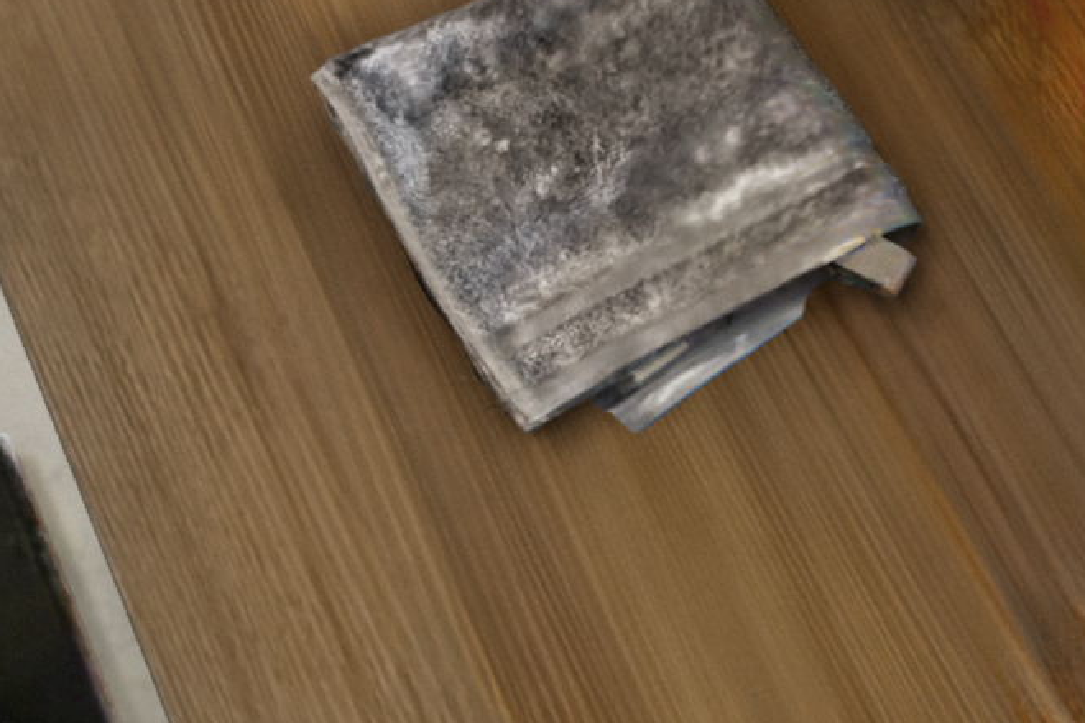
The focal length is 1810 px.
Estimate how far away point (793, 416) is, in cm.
68.2
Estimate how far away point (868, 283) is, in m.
0.688
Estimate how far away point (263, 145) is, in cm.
71.1
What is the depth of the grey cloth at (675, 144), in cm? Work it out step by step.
Physical size: about 17.6 cm
Edge pixels: (417, 280), (819, 69)
Size in the image = sqrt((819 - 417)^2 + (280 - 69)^2) = 454 px
Distance = focal length * physical size / size in the image = 1810 * 17.6 / 454 = 70.2 cm
